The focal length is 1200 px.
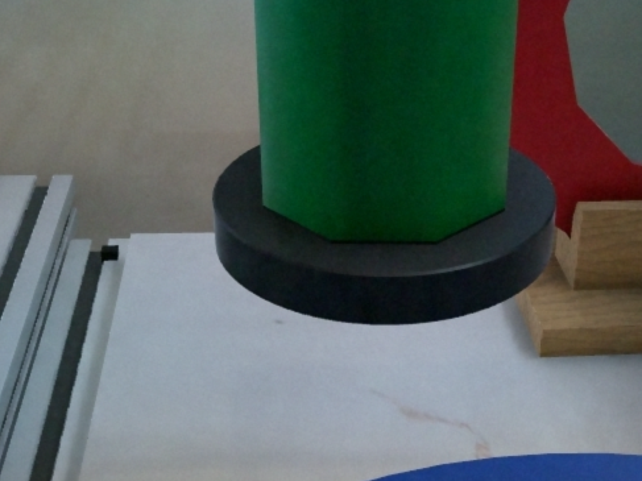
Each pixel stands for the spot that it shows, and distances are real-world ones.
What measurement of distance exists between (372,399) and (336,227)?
1.069ft

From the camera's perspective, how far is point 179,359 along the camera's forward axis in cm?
48.4

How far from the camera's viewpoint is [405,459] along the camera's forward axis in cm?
42.7

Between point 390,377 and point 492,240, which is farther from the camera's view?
point 390,377

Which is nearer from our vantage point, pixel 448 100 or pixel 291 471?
pixel 448 100

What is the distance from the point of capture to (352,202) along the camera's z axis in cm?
13.8

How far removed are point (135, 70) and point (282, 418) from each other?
237mm

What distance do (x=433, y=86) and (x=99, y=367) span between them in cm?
39.7

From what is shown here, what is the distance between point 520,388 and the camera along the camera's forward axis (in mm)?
466

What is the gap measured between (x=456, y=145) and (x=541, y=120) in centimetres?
35.4

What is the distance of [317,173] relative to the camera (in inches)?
5.45

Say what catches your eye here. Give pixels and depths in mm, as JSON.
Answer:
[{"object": "green cylinder", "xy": [392, 38], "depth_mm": 128}]

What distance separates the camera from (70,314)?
0.544 m

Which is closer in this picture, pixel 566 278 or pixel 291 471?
pixel 291 471

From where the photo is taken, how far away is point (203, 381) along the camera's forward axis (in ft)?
1.541

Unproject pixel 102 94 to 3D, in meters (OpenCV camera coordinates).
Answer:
(-0.112, -0.075, 0.617)

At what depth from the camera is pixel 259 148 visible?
16.5 centimetres

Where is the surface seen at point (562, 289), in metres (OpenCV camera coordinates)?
(0.102, 0.021, 0.505)
